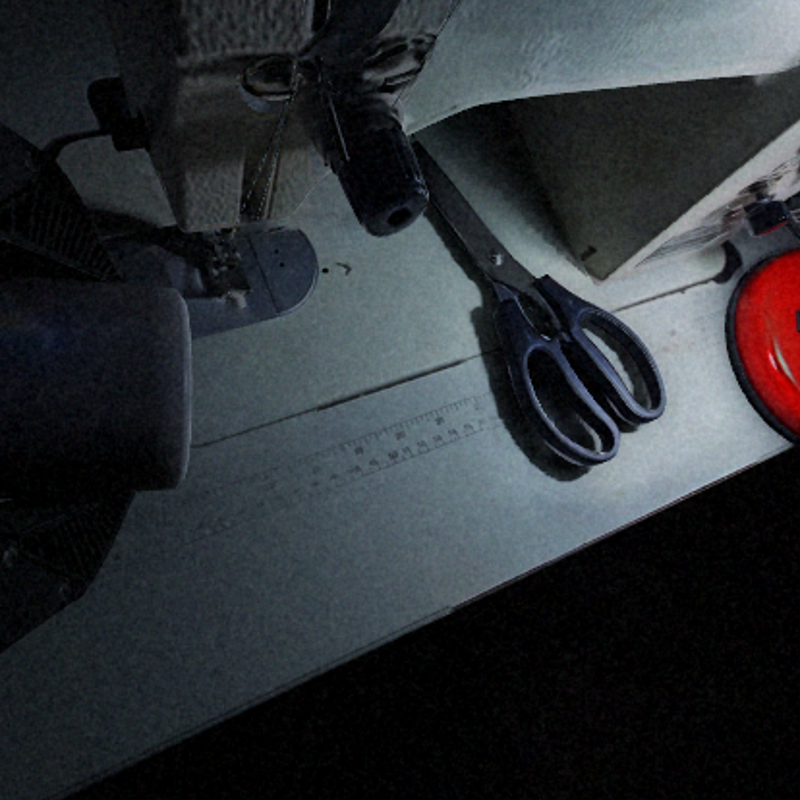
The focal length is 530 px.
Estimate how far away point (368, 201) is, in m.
0.151
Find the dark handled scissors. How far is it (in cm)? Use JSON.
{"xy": [509, 317], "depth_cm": 30.3}
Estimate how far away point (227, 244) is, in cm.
27.2
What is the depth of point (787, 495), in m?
1.328
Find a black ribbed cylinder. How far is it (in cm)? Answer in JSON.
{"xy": [368, 178], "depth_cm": 14.9}
